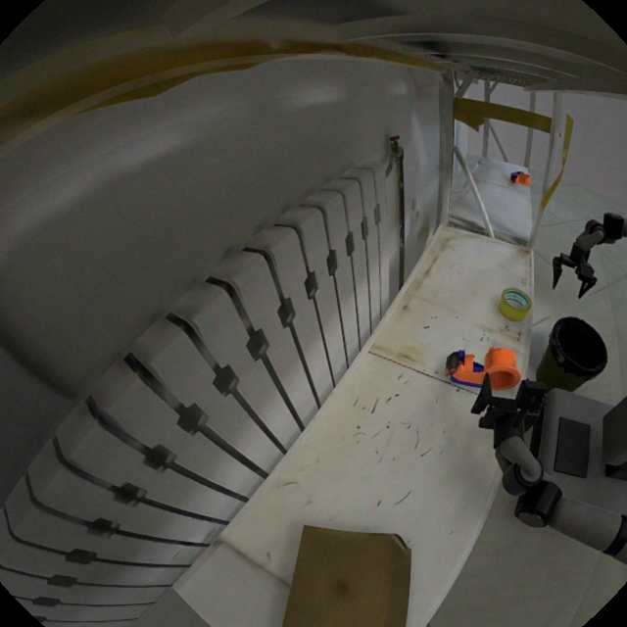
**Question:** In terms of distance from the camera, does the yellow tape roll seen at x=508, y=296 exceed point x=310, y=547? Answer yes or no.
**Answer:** yes

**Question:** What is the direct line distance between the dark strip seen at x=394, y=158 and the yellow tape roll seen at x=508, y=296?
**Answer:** That's roughly 52.7 cm.

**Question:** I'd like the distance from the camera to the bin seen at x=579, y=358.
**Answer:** Roughly 84.8 cm.

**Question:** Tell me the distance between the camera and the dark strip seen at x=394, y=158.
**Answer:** Estimated at 73.9 cm.

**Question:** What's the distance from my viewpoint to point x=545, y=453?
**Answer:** Close to 62.2 cm.

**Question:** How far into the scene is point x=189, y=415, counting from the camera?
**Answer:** It's 33.6 cm away.

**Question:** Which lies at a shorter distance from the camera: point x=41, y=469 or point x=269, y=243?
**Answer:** Point x=41, y=469, I think.

